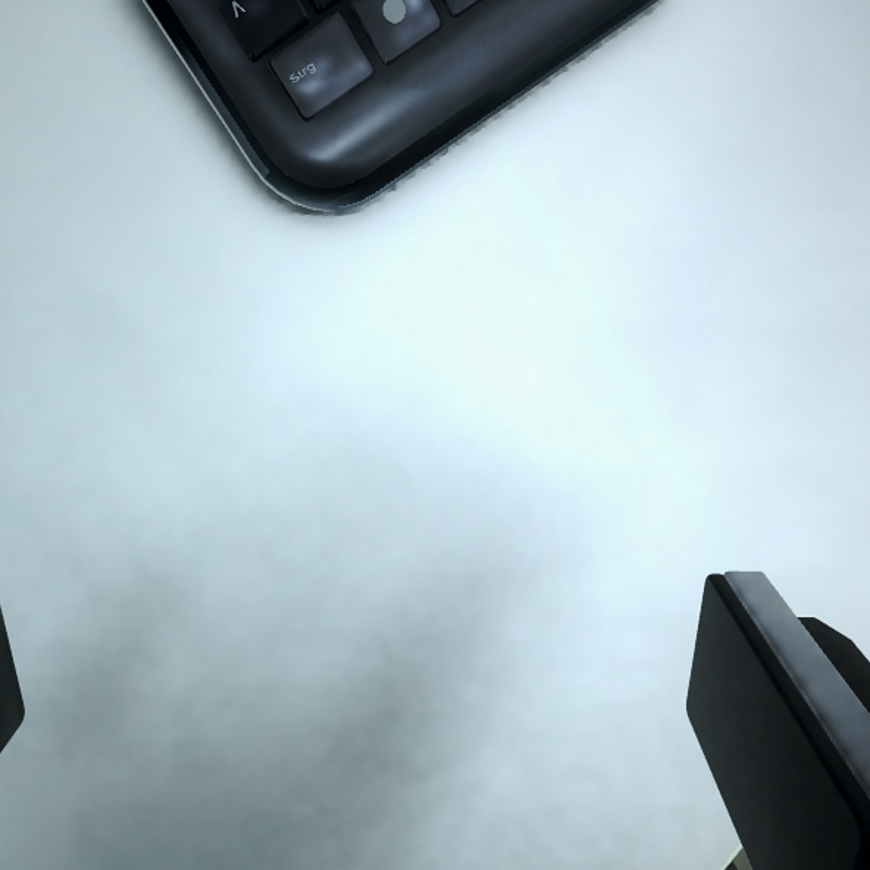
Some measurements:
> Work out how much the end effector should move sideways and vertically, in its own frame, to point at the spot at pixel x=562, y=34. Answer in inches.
right: 2 inches / up: 4 inches
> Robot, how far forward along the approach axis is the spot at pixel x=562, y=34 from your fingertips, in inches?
6 inches
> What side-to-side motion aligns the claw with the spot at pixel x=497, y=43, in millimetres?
right: 25 millimetres
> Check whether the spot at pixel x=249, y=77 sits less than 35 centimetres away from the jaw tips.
yes
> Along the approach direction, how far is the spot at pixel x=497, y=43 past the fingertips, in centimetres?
15 centimetres
